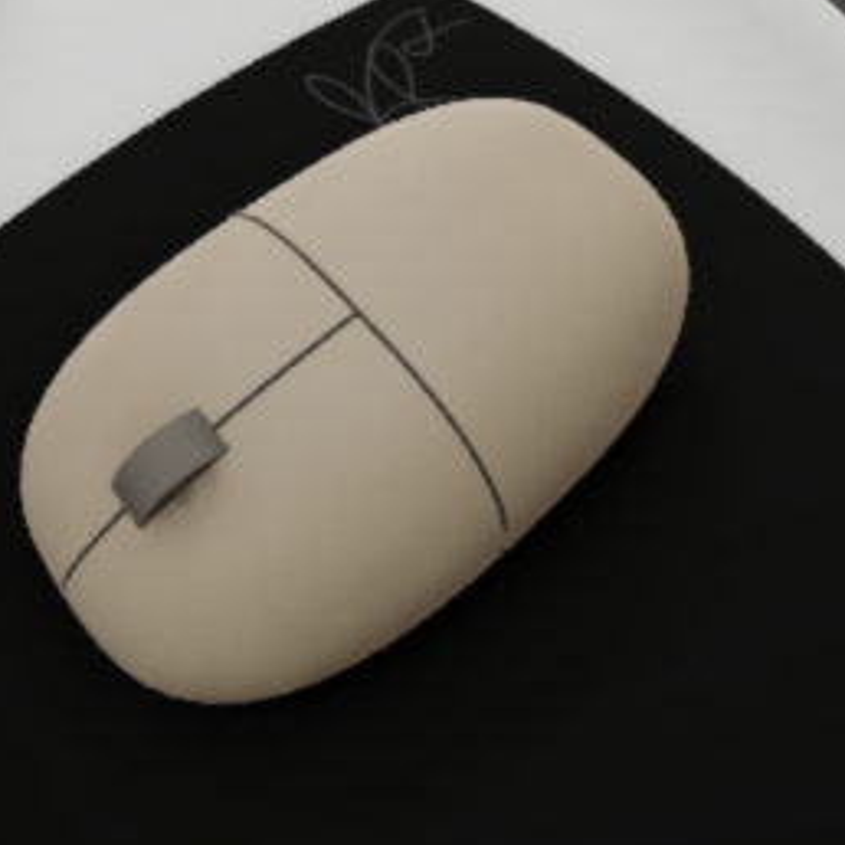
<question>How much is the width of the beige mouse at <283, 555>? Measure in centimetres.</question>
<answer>5.2 centimetres</answer>
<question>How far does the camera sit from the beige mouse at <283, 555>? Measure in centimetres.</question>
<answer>6.5 centimetres</answer>
